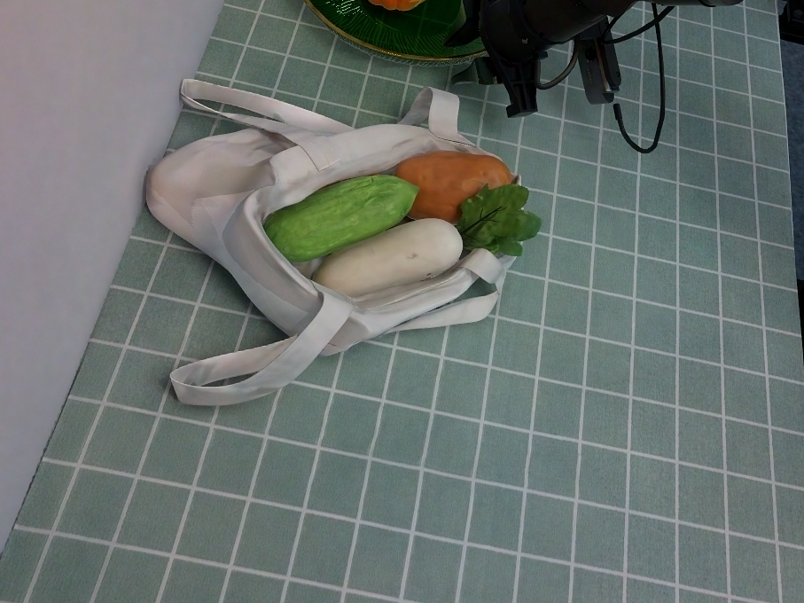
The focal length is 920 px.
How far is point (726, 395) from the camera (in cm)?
76.0
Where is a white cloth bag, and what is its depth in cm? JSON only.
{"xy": [197, 199], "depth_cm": 72.1}
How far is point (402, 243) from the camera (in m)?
0.703
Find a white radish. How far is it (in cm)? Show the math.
Pixel: (404, 262)
Endpoints: (319, 265), (531, 212)
Span in the image = √((531 - 319)² + (265 - 212)²) = 219 px
Actual span ≈ 17.5 cm
Depth = focal length · actual span / span in the image = 920 · 17.5 / 219 = 73.5 cm
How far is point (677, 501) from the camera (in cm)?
70.1
